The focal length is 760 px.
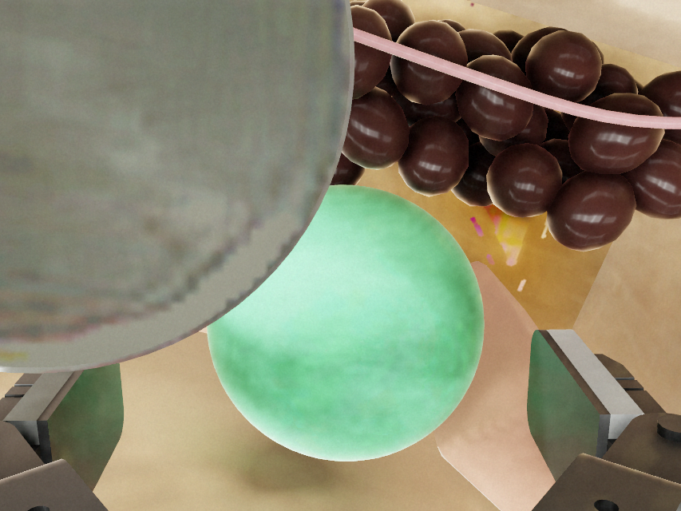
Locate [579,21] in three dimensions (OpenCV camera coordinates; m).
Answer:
(0.065, -0.064, 0.207)

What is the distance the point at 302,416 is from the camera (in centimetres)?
15.4

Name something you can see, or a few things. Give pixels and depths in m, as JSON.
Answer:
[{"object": "dark grapes", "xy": [558, 165], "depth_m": 0.181}]

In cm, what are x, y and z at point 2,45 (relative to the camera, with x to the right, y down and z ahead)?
(-3.2, -2.0, 7.1)

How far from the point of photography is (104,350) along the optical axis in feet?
0.262

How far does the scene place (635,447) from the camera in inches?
3.96

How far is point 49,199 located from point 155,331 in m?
0.018

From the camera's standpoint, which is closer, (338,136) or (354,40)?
(338,136)

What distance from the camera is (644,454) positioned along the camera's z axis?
0.099 meters

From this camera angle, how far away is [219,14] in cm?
7.6

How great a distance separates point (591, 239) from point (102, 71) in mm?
129

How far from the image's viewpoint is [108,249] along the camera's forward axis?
0.078 meters

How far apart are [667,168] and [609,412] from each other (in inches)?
3.25

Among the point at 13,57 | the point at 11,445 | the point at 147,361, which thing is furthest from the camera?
the point at 147,361

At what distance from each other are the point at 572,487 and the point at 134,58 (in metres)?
0.065

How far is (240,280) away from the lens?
8.3 centimetres

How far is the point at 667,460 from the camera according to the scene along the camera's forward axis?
0.320ft
